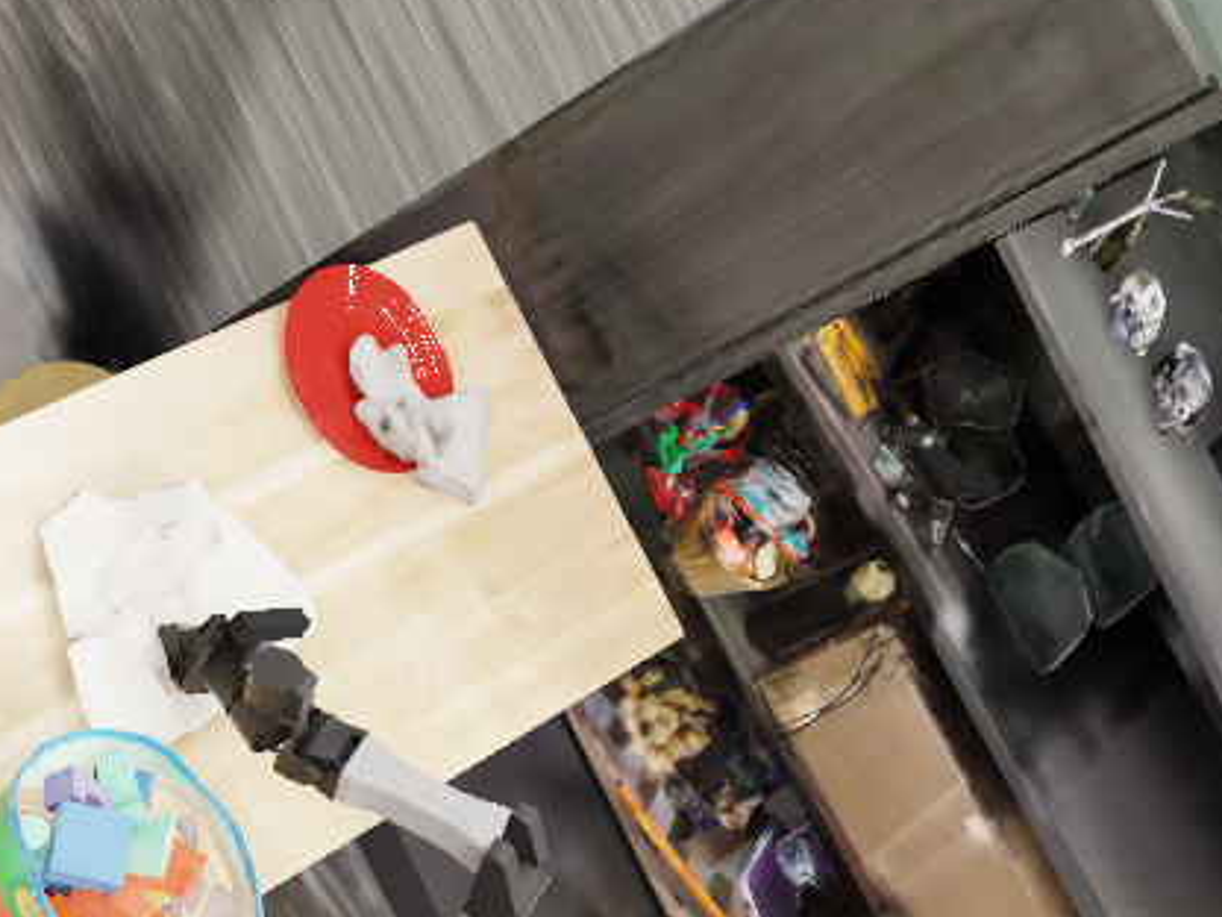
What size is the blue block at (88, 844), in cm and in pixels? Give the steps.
Physical size ≈ 7.9 cm
Endpoints: (79, 887), (97, 808)
Apparent size = sqrt((97 - 79)^2 + (887 - 808)^2) = 81 px
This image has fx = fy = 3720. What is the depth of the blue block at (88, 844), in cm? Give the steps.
Distance from the camera = focal length * physical size / apparent size = 3720 * 7.9 / 81 = 362.8 cm
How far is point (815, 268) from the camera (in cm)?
477.3
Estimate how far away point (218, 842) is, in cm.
379.6
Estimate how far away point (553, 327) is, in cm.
504.1
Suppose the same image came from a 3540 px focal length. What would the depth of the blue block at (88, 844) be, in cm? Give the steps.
Distance from the camera = focal length * physical size / apparent size = 3540 * 7.9 / 81 = 345.3 cm
